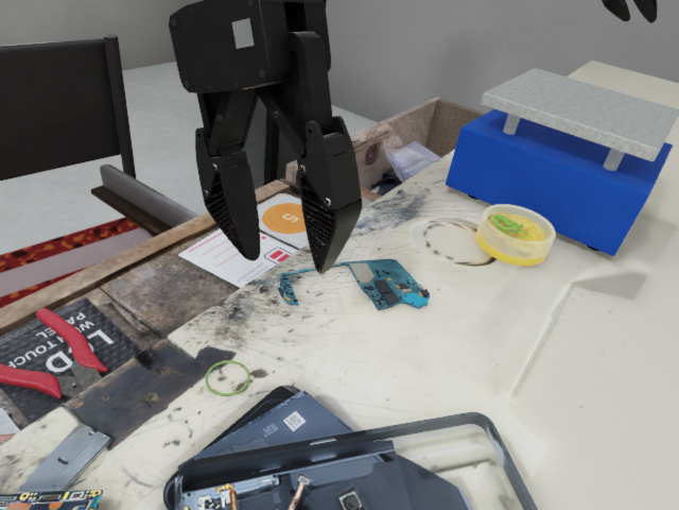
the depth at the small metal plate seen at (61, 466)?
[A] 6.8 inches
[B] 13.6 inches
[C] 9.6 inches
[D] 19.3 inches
[C]
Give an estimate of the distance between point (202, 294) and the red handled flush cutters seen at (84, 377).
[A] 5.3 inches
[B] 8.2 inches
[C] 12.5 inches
[A]
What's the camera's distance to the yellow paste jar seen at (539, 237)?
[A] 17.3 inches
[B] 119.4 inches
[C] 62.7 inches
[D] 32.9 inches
[A]
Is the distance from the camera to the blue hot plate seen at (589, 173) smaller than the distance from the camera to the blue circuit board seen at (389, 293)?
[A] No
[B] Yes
[A]
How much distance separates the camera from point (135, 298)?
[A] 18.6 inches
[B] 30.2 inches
[A]
